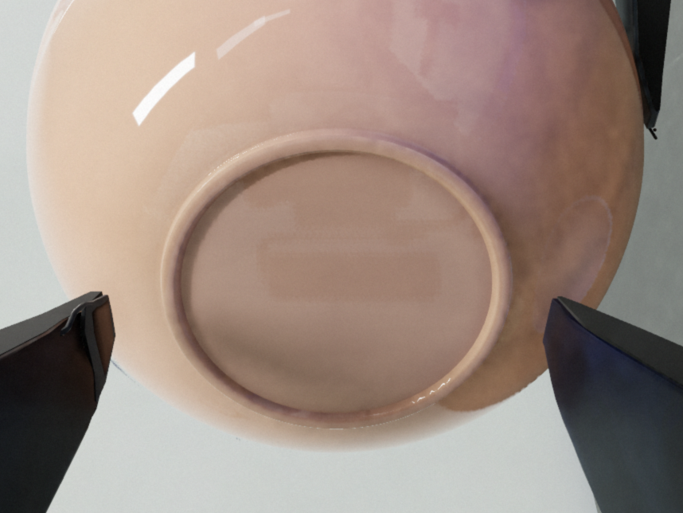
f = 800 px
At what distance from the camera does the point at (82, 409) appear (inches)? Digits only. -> 4.8
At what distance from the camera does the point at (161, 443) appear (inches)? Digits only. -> 29.3
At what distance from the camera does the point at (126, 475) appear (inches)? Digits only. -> 28.4
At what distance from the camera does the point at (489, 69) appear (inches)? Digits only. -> 5.2
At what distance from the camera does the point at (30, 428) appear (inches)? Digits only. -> 4.2
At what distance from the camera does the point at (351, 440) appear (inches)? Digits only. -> 6.6
